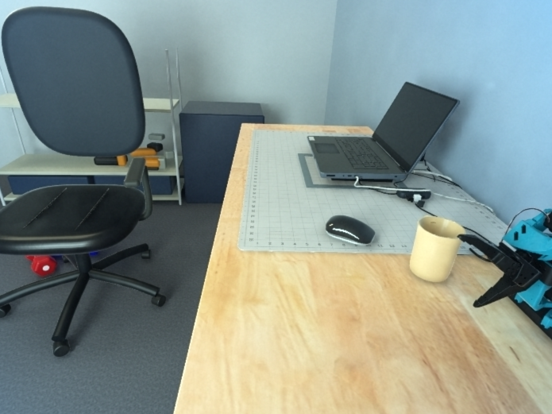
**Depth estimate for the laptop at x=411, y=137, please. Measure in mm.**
I'd estimate 1018 mm.

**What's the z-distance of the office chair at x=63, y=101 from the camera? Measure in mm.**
The office chair at x=63, y=101 sits about 1487 mm away.

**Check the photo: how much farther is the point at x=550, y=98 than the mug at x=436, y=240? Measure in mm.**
155 mm behind.

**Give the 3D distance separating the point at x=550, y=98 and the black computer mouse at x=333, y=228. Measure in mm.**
Estimated: 546 mm.

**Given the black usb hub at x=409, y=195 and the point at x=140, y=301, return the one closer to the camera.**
The black usb hub at x=409, y=195 is nearer.

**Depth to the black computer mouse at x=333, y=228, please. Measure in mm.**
Approximately 716 mm.

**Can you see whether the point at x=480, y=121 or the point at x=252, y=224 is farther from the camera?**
The point at x=480, y=121 is deeper.

